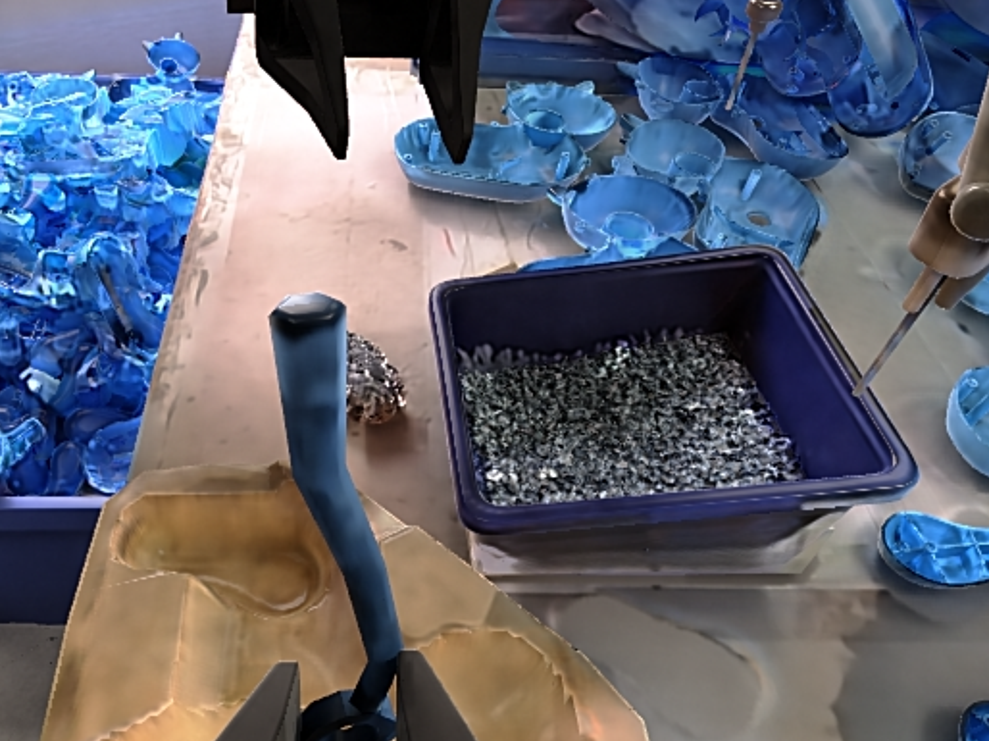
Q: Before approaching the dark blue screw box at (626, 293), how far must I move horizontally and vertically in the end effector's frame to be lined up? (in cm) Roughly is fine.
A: The gripper should go 12 cm right and 3 cm down.
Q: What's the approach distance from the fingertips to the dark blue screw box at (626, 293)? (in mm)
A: The dark blue screw box at (626, 293): 291 mm.
